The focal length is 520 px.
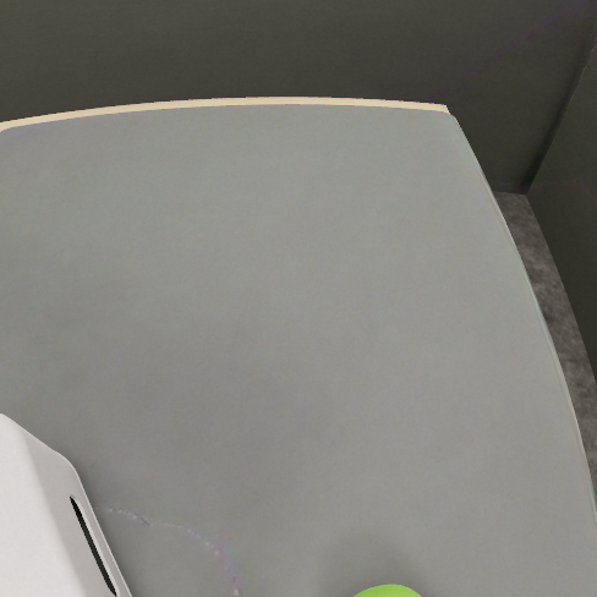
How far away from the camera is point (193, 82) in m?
1.47

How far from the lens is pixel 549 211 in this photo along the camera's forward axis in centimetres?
163.8

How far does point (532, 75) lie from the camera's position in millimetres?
1435

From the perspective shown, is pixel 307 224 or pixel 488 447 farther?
pixel 307 224

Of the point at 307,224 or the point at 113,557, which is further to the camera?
the point at 307,224

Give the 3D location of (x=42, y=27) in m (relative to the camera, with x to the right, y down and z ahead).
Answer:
(-0.711, -0.812, 1.261)

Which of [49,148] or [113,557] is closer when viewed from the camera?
[113,557]

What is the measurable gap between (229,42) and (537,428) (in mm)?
1348

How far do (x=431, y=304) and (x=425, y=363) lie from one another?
6.3 centimetres

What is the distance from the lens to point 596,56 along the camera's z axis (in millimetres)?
1278

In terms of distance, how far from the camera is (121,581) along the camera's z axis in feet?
0.91

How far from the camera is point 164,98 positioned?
4.930 ft

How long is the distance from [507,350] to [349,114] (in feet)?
1.18

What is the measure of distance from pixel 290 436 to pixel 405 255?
0.21 m

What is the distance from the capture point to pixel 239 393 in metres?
0.38

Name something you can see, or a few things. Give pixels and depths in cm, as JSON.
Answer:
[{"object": "white plastic bin", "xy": [0, 581], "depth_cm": 19.9}]

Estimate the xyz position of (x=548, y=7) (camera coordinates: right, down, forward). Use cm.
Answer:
(73.7, -84.9, 125.3)

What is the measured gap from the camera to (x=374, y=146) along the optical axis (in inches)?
23.16
